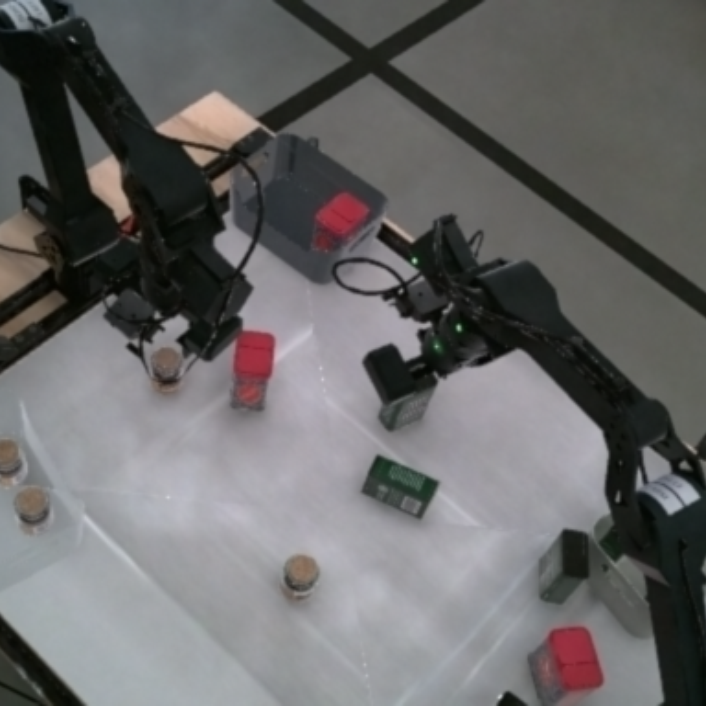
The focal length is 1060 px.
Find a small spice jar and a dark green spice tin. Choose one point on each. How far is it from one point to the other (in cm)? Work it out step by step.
Small spice jar: pixel (26, 508), depth ≈ 114.3 cm
Dark green spice tin: pixel (403, 480), depth ≈ 122.1 cm
Offset across the image ≈ 41.5 cm
Depth offset = 122.1 − 114.3 = 7.8 cm
Distance = √(offset across the image² + depth offset²) = √(41.5² + 7.8²) = 42.2 cm
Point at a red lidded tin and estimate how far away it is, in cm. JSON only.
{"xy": [572, 673], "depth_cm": 109.4}
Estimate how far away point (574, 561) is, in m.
1.17
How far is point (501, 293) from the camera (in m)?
1.00
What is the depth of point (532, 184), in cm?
277.9
